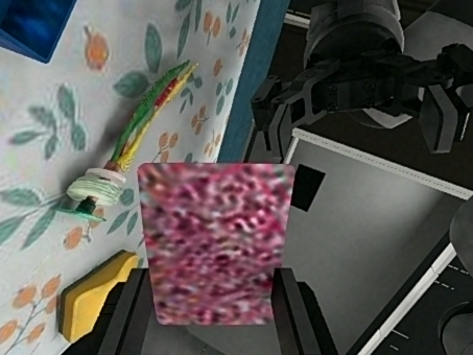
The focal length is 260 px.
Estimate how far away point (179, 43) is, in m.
0.286
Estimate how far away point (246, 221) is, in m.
0.101
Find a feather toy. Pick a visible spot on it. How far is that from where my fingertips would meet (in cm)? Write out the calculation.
Where the fingertips would meet: at (211, 289), depth ≈ 11.3 cm
Feather toy: at (107, 191), depth ≈ 21.5 cm
Ahead = object depth - fingertip depth = 21.5 - 11.3 = 10.2 cm
Right of the fingertips ≈ -8.8 cm
Down from the fingertips ≈ -3.8 cm
Distance = √(ahead² + right² + down²) = √(10.2² + (-8.8)² + (-3.8)²) = 14.0 cm
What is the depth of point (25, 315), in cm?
23.8
